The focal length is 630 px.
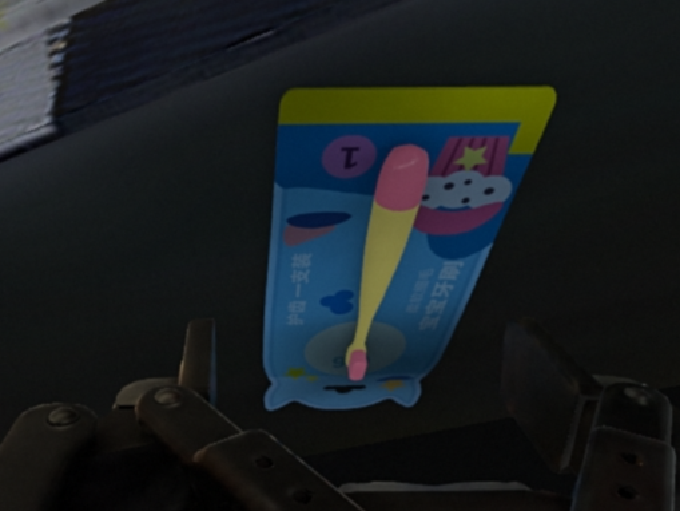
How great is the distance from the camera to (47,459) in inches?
3.59

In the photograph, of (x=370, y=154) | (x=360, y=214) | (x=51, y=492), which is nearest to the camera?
(x=51, y=492)

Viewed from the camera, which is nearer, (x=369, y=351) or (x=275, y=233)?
(x=275, y=233)

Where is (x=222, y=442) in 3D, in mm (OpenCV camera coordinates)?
(-18, 28, 93)

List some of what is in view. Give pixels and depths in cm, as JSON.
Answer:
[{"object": "blue pack", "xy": [348, 218], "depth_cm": 23.3}]

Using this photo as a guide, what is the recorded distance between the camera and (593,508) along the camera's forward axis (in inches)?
3.35

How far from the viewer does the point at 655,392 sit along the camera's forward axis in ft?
0.411

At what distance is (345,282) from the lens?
26.2cm

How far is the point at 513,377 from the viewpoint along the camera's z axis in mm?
161

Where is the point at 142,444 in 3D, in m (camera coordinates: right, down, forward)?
(-0.035, 0.033, 0.106)

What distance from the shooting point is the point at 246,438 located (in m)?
0.094

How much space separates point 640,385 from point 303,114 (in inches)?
4.66

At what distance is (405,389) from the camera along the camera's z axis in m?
0.339

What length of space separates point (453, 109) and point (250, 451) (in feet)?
0.463

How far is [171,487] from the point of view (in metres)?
0.110

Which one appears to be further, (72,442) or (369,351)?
(369,351)

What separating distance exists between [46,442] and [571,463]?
104 millimetres
